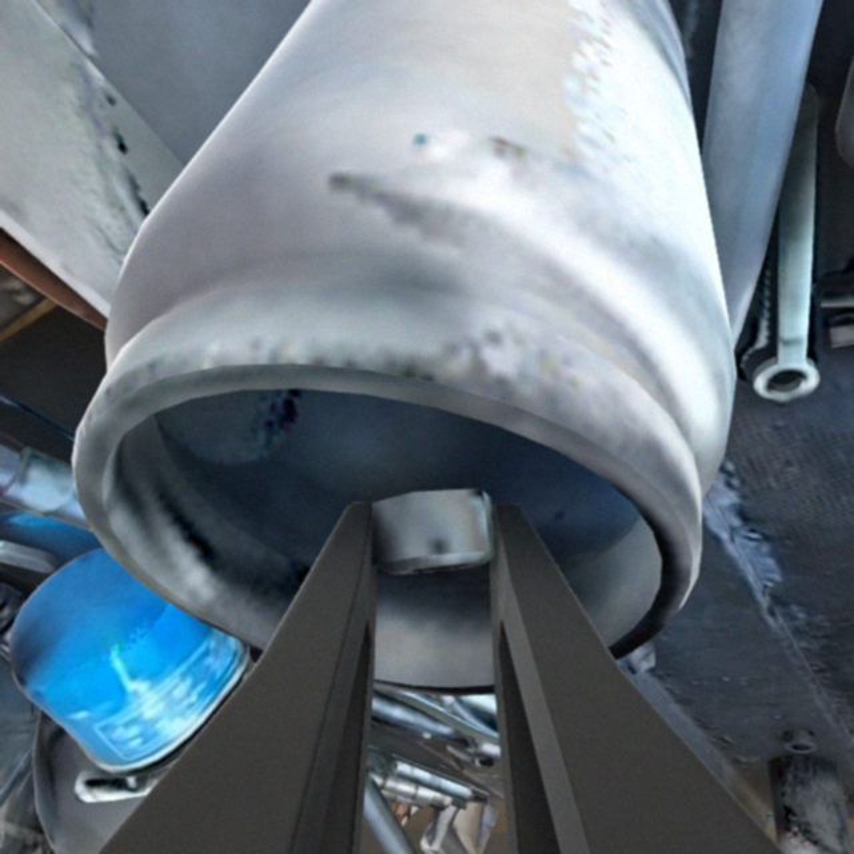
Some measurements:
> Robot self-check: advance 6 cm in gripper direction; still short of the small spanner near (797, 183)? (yes/no)
Yes
> Would the gripper have to move left or right to meet the small spanner near (797, 183)?
Right
